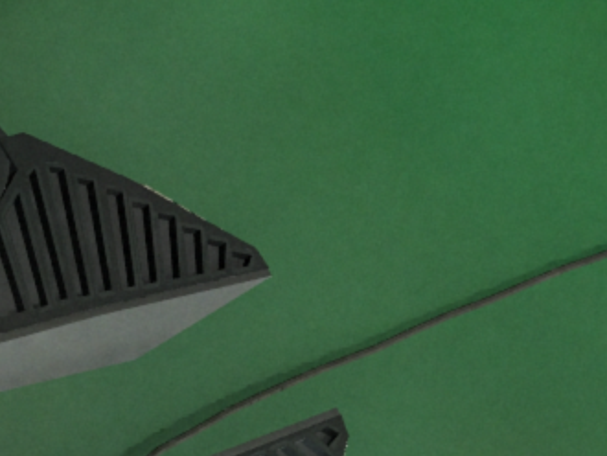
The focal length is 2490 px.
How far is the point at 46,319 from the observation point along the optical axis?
0.299m

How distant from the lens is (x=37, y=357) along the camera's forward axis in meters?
0.315

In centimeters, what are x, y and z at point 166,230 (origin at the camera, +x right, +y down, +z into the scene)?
(-1.8, 0.0, 32.8)

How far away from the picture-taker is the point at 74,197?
31.5 cm

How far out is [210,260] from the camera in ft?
1.090

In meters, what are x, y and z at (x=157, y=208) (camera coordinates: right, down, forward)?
(-0.019, -0.003, 0.327)

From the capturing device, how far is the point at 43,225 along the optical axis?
12.16 inches

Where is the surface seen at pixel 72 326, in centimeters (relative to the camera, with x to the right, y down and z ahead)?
(-2.8, 1.2, 30.5)

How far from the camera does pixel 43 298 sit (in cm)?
30.2

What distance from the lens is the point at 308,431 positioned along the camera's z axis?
0.328 metres

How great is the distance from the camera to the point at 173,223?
1.077ft

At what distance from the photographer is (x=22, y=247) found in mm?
304

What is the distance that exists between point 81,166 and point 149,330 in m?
0.028
